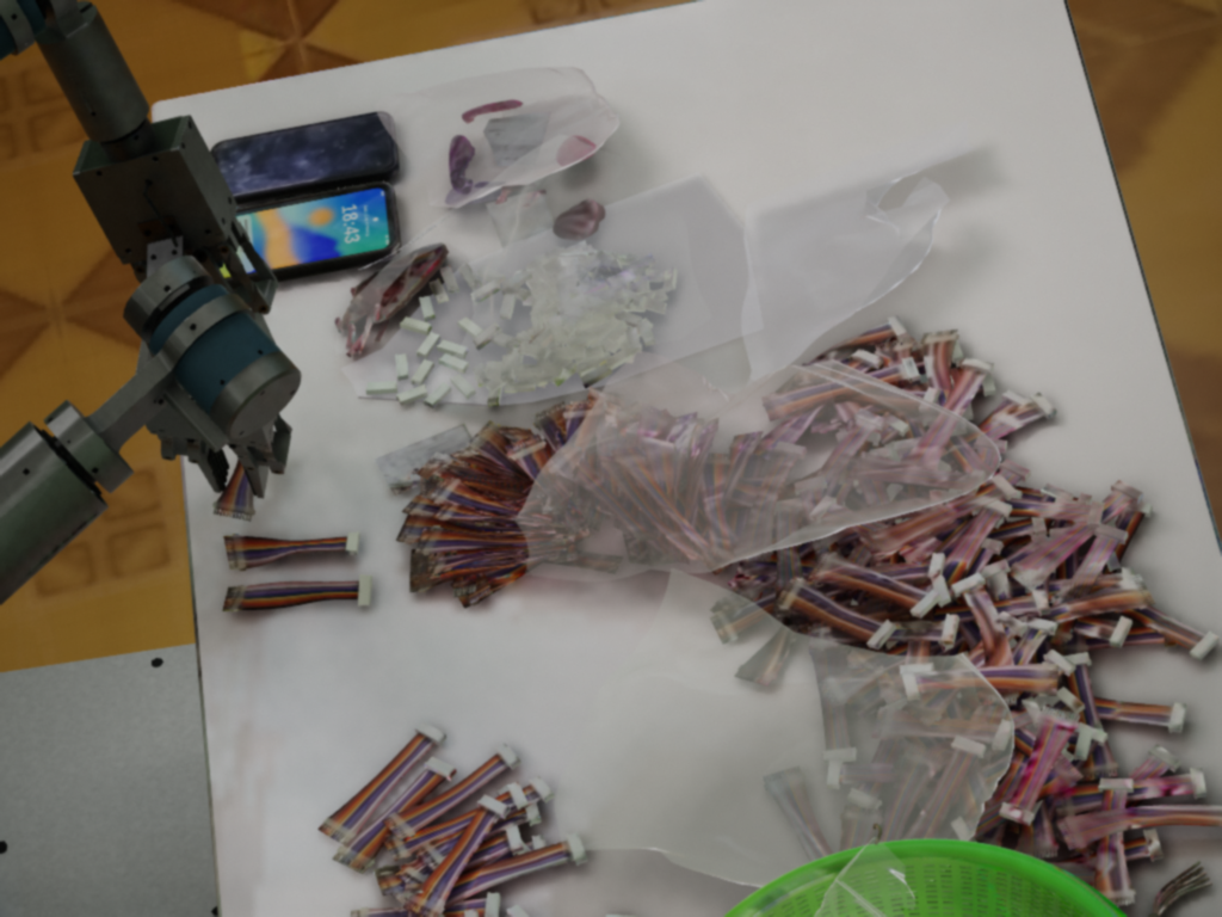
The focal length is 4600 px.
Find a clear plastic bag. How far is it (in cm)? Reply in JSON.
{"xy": [758, 765], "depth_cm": 295.0}
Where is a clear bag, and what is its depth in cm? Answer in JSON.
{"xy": [810, 453], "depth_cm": 303.1}
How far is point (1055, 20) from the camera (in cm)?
345.4
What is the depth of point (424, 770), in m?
3.05
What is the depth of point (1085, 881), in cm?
290.8
